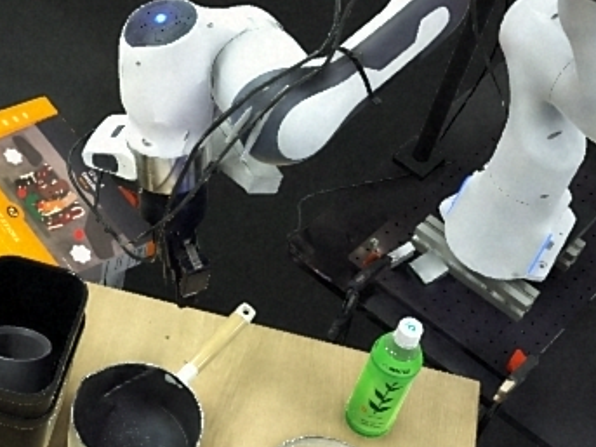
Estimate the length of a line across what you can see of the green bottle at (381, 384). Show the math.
Physical span ≈ 6.3 cm
Endpoints: (359, 374), (404, 396)
Span in pixels = √((404 − 359)² + (396 − 374)²) = 50 px
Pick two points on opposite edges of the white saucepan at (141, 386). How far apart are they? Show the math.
Physical span ≈ 14.0 cm
Endpoints: (99, 369), (202, 412)
Span in pixels = √((202 − 99)² + (412 − 369)²) = 112 px
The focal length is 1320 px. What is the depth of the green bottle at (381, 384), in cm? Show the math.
Distance = focal length × physical span / span in pixels = 1320 × 6.3 / 50 = 166.3 cm
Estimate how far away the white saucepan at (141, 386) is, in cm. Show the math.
Distance = focal length × physical span / span in pixels = 1320 × 14.0 / 112 = 165.0 cm
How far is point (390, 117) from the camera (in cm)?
323.5
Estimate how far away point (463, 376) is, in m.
1.879
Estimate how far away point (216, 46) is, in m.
1.254
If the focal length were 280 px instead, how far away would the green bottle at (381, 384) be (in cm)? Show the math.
Distance = focal length × physical span / span in pixels = 280 × 6.3 / 50 = 35.3 cm
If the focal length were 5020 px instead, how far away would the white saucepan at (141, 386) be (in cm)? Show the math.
Distance = focal length × physical span / span in pixels = 5020 × 14.0 / 112 = 627.5 cm
